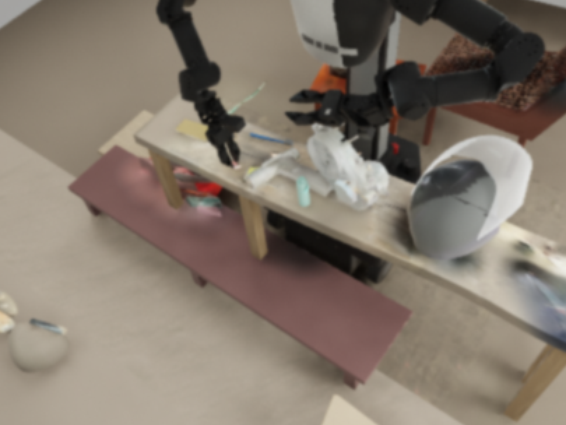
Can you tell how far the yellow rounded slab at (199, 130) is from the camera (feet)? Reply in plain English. The distance from the camera to the yellow rounded slab at (199, 130) is 6.8 feet.
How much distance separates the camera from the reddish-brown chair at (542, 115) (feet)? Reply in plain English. Seen from the camera, the reddish-brown chair at (542, 115) lies at a depth of 7.6 feet.
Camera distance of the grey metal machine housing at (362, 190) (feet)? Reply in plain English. From the viewpoint of this photo, the grey metal machine housing at (362, 190) is 5.6 feet away.
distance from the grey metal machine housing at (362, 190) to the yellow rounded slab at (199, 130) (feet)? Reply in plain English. In the real scene, the grey metal machine housing at (362, 190) and the yellow rounded slab at (199, 130) are separated by 2.4 feet, point to point.
